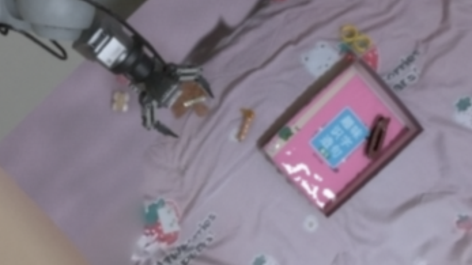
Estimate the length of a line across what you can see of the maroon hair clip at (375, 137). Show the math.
Real size ≈ 10.6 cm
Edges: (369, 158), (383, 117)
Size in the image = √((383 − 369)² + (158 − 117)²) = 43 px
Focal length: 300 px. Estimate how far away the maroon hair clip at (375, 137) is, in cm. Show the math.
Distance = focal length × real size ÷ size in the image = 300 × 10.6 ÷ 43 = 74.0 cm
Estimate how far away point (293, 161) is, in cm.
74.2
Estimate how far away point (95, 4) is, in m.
0.328
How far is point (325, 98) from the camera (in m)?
0.740
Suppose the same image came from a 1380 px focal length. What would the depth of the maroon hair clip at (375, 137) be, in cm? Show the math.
Distance = focal length × real size ÷ size in the image = 1380 × 10.6 ÷ 43 = 340.2 cm
